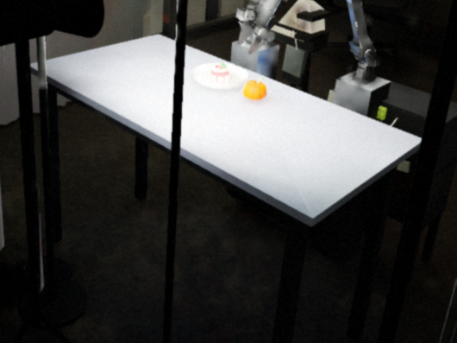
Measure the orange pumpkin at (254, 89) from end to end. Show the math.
Real span ≈ 8.0 cm
Endpoints: (242, 93), (266, 87)
Span in the image = √((266 - 242)² + (93 - 87)²) = 25 px
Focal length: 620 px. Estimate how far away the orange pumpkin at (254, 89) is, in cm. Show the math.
Depth = focal length · real span / span in the image = 620 · 8.0 / 25 = 198.4 cm
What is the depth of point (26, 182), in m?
1.579
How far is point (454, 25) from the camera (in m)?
0.997
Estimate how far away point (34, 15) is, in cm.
138.6
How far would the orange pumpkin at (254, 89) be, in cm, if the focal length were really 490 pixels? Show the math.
Depth = focal length · real span / span in the image = 490 · 8.0 / 25 = 156.8 cm
